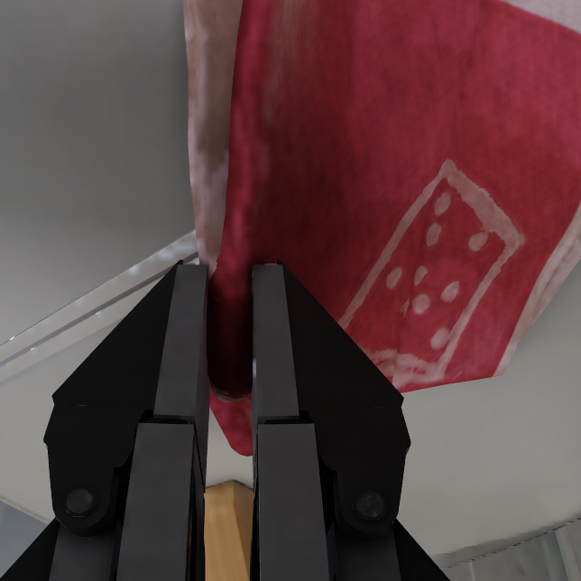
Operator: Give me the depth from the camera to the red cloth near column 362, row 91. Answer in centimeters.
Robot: 10
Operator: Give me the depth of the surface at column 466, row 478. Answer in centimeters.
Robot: 32
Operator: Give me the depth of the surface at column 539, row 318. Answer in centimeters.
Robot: 20
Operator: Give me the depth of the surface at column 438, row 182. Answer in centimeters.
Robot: 13
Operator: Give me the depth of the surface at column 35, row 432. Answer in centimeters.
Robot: 24
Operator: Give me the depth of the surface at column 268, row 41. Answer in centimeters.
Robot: 8
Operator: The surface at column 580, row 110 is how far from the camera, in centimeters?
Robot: 12
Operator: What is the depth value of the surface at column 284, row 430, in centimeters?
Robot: 6
